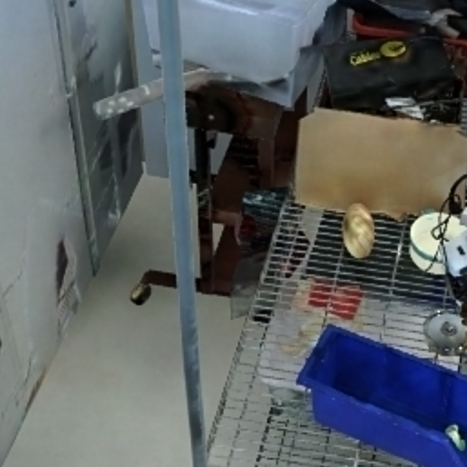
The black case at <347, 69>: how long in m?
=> 0.27 m.
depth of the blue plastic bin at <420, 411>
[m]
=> 2.14 m.
